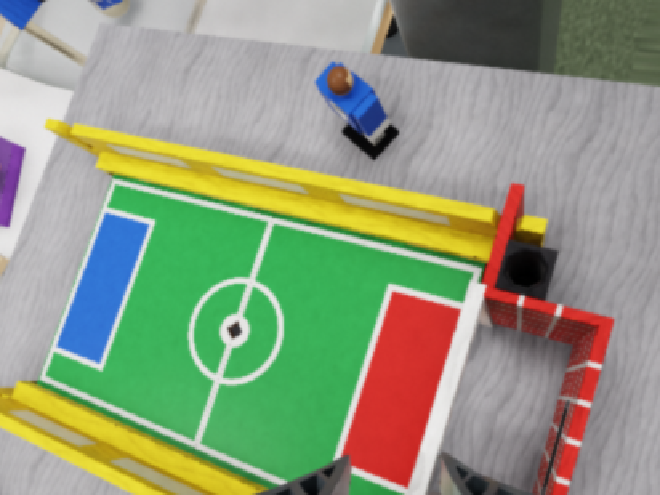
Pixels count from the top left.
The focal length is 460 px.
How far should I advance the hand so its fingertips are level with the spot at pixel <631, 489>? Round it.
3 inches.
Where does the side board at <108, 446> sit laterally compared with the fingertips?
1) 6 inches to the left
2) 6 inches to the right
1
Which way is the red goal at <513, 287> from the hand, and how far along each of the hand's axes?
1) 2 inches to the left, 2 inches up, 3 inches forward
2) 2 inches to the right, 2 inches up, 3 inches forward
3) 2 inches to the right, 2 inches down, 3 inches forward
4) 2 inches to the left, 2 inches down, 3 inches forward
2
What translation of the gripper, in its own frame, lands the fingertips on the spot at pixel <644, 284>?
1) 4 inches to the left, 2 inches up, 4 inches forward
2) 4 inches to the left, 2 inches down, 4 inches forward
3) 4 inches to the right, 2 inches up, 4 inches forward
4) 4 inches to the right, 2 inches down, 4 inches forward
3
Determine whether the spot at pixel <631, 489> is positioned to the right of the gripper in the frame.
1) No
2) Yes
2
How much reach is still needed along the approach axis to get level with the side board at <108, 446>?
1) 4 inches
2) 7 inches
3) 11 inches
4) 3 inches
1
